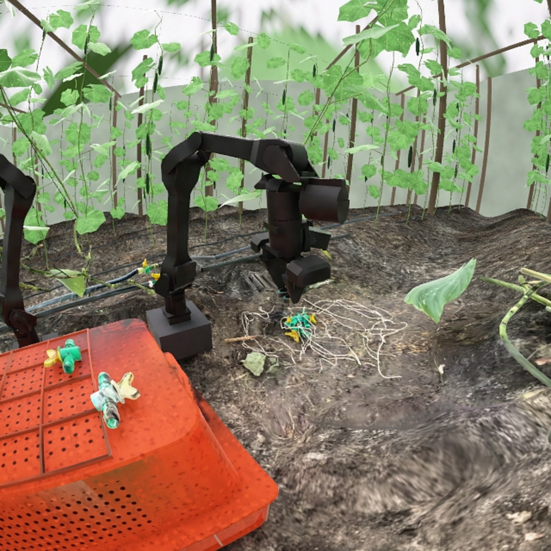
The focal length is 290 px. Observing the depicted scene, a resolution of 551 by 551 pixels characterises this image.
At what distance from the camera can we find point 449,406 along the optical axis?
1.209 ft

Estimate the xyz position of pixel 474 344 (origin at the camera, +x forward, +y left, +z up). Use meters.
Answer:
(0.541, -0.466, -0.162)

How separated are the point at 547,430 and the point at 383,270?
115.0cm

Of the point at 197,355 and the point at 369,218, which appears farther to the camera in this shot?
the point at 369,218

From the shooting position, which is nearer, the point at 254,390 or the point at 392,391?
the point at 392,391

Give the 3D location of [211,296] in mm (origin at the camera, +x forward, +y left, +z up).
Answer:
(945, 217, -71)

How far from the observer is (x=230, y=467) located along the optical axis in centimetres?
27.9

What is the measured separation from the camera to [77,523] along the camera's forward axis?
0.15 metres

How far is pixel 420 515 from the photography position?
0.24 m

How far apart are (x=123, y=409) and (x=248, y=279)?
79.9 centimetres

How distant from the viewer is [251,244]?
55.1 centimetres

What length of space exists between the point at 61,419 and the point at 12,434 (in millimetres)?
69

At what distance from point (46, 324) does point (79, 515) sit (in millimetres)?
785

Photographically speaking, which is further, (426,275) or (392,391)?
(426,275)

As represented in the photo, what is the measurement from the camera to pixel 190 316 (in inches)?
28.76

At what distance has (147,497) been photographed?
0.661ft

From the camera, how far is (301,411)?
556 mm
